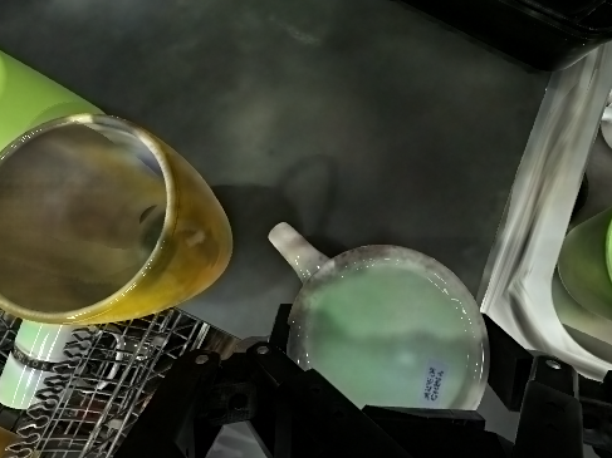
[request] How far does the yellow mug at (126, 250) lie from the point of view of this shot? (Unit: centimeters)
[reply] Roughly 21.1 cm.
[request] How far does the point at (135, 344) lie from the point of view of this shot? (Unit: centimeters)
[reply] Roughly 51.0 cm.
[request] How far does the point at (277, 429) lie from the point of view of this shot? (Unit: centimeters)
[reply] Roughly 8.9 cm.
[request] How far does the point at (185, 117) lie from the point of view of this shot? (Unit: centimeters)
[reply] Roughly 25.1 cm.
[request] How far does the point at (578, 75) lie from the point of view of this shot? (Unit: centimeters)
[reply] Roughly 24.1 cm.
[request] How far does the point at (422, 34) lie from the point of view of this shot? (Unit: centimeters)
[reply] Roughly 25.7 cm.
